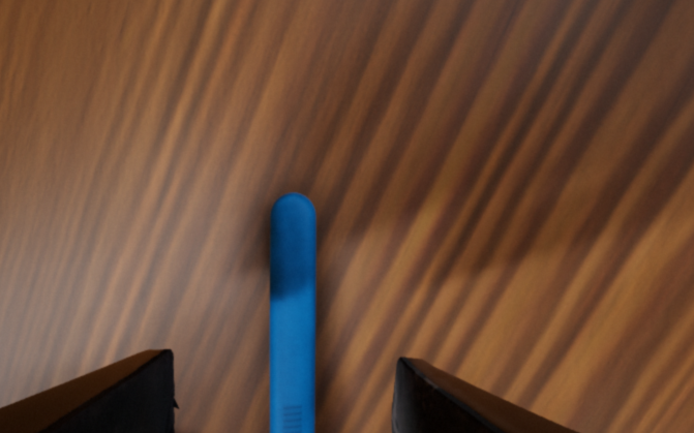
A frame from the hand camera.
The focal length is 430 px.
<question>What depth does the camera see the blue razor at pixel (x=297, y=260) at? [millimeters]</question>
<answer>About 92 millimeters</answer>
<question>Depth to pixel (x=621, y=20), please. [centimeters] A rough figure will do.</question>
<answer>About 10 centimeters</answer>
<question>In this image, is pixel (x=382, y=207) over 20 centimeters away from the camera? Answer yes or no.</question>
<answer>No</answer>
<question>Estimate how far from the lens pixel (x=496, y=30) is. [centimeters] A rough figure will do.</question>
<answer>About 10 centimeters</answer>
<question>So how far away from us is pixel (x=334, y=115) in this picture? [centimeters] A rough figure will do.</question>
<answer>About 10 centimeters</answer>
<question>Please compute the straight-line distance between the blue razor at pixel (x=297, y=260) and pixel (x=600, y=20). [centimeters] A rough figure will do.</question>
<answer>About 8 centimeters</answer>
